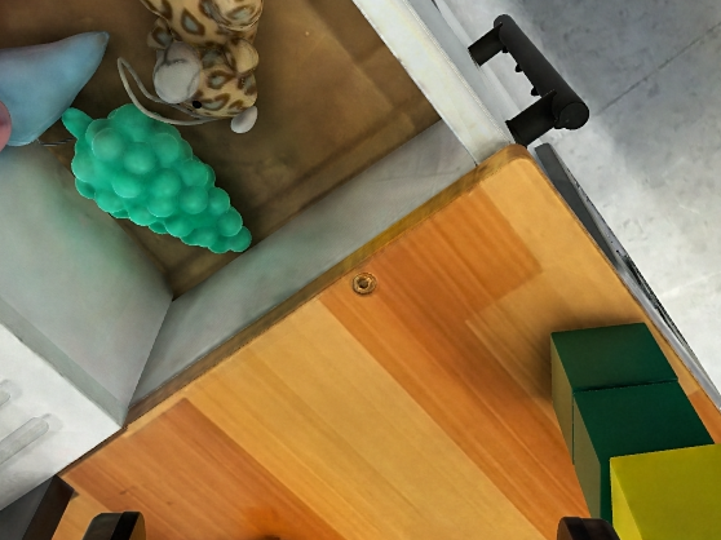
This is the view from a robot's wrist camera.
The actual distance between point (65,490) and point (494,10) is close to 624 millimetres.
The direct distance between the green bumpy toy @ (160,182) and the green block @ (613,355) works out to 171 millimetres.
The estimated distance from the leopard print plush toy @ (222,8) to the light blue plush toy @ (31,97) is 91 millimetres.
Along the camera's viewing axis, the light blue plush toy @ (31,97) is 285 millimetres out.
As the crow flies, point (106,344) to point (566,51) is 618 millimetres.
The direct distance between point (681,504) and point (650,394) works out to 42 millimetres.
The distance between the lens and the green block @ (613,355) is 231 millimetres.
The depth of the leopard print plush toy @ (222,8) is 244 millimetres.
